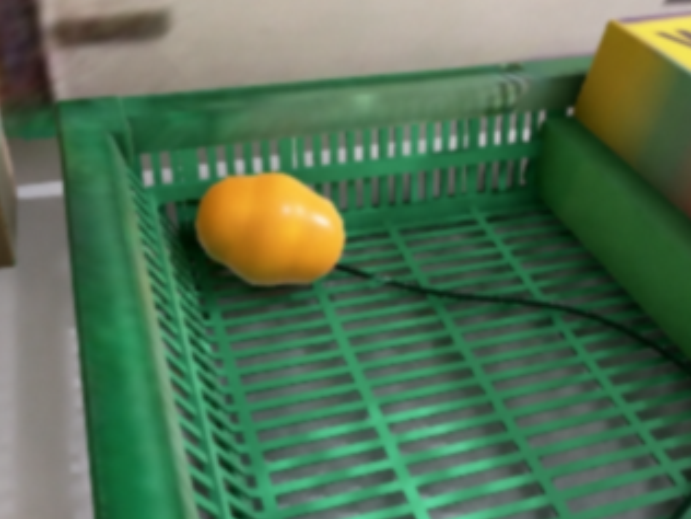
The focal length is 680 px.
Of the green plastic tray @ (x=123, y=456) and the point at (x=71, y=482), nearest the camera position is the green plastic tray @ (x=123, y=456).
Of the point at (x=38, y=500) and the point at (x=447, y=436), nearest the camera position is the point at (x=38, y=500).
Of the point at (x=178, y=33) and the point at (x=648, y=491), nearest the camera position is the point at (x=648, y=491).
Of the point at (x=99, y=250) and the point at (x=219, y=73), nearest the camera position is the point at (x=99, y=250).
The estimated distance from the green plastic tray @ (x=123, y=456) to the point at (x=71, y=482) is 60 millimeters.
